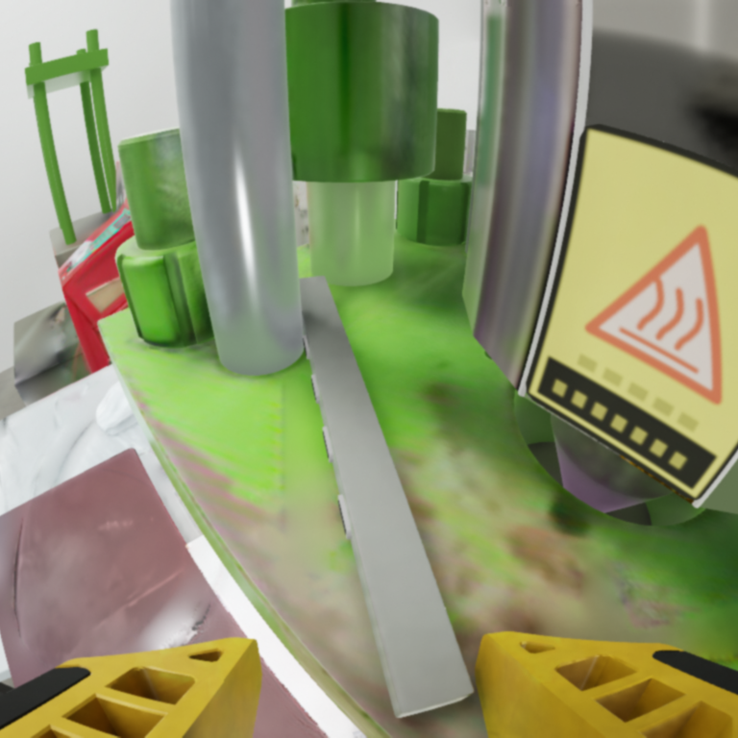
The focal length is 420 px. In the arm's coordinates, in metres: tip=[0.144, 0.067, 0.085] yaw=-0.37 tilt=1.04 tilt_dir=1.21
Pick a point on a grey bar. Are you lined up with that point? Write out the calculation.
Grey bar: at (385, 559)
Spot straight below the gripper: (367, 668)
Error right in the picture ≈ 0.004 m
Error up in the picture ≈ 0.022 m
Picture right, in the arm's axes = (cos(yaw), sin(yaw)) = (cos(-0.37), sin(-0.37)) = (0.932, -0.362)
Picture up, in the arm's axes = (-sin(yaw), cos(yaw)) = (0.362, 0.932)
Move = error right × picture right + error up × picture up = 0.004 × (0.932, -0.362) + 0.022 × (0.362, 0.932) = (0.012, 0.019) m
Goal = tip + move = (0.144, 0.067) + (0.012, 0.019) = (0.156, 0.086) m
Length of the move = √(0.012² + 0.019²) = 0.022 m
Lined up (within 0.02 m)? 0.022 ≥ 0.02, so no
